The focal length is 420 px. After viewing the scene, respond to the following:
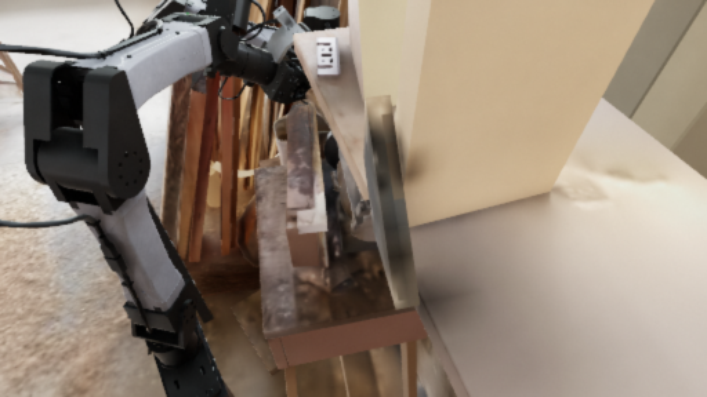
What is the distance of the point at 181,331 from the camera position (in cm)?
58.8

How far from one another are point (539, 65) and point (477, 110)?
1.88 inches

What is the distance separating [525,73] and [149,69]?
1.260 feet

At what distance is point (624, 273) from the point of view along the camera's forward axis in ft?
1.119

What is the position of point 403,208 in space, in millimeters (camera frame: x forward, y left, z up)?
(324, -39, -8)

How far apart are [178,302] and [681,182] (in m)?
0.611

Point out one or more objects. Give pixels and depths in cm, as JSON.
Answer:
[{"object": "golden-brown wood strip", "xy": [256, 126], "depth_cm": 198.0}, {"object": "dark slab", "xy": [392, 246], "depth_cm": 32.4}, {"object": "thick beam", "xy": [174, 137], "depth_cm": 138.4}, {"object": "long reddish beam", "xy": [227, 189], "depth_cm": 169.4}]

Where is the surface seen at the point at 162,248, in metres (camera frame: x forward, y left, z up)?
(0.535, 0.246, -0.065)

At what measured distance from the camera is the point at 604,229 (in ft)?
1.216

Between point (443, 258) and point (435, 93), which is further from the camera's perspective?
point (443, 258)

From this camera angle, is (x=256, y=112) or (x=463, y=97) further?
(x=256, y=112)

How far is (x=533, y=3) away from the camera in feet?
0.776

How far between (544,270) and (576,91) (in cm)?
14.3

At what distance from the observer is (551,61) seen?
274 millimetres

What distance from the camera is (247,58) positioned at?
656mm

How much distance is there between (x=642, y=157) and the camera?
0.433 meters

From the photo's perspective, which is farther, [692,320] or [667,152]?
[667,152]

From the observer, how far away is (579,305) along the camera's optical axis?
1.056 ft
